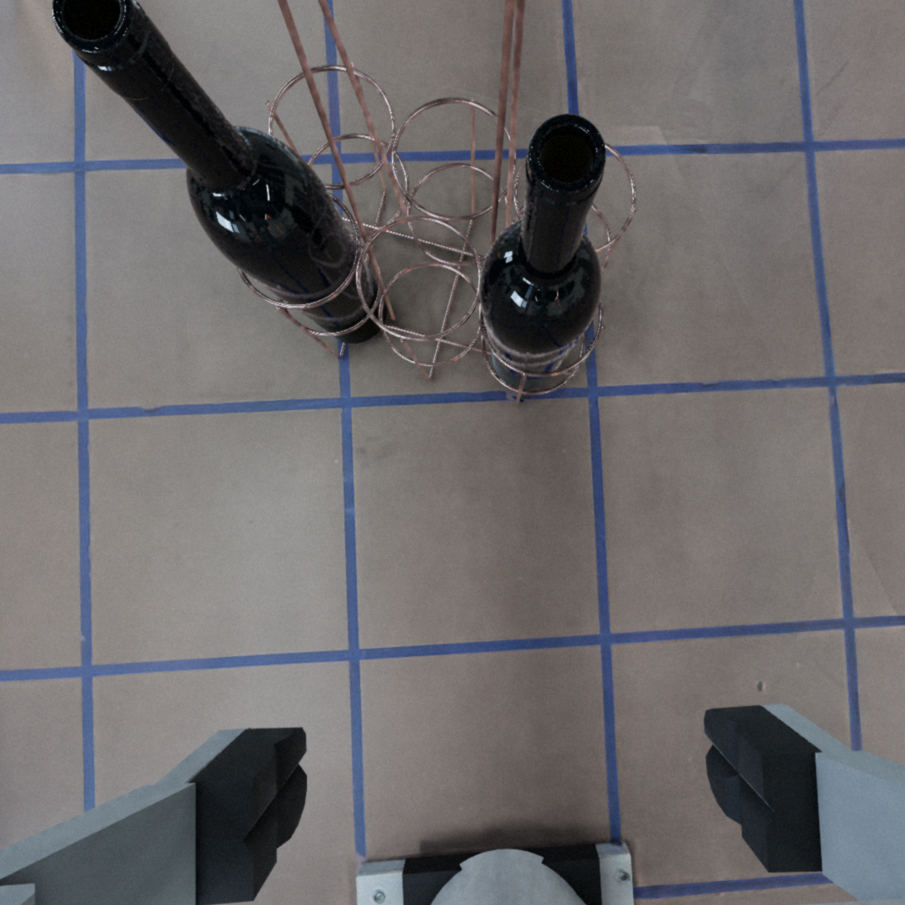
Query: Along the gripper's pointing direction, how far is the fingertip plane from the black wine bottle @ (552, 252) (centimeters)?
Result: Close to 9 centimetres.
Query: Relative to the hand, does the black wine bottle @ (552, 252) fall on the left or right?
Result: Right, that's it.
Query: How far off are the gripper fingertips from the spot at (393, 657) (centimeters)?
Result: approx 34 centimetres
Query: Depth to the spot at (505, 53), please. Give it in centimeters.
Result: Somewhere near 15 centimetres.
